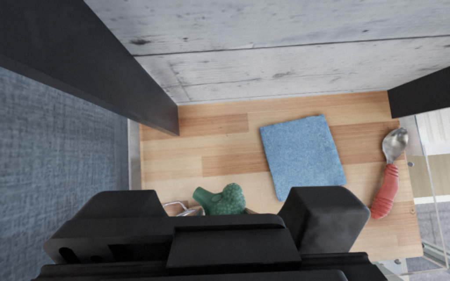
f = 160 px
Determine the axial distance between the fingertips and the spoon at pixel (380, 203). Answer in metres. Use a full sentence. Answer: The spoon at pixel (380, 203) lies ahead of the gripper tips, along the gripper axis, by 0.036 metres.
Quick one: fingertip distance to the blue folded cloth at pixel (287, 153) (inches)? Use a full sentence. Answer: Measured at the fingertips, my distance to the blue folded cloth at pixel (287, 153) is 5.0 inches.
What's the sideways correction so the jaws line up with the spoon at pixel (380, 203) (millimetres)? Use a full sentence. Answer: The lateral move that lines the hand up with the spoon at pixel (380, 203) is 216 millimetres to the right.
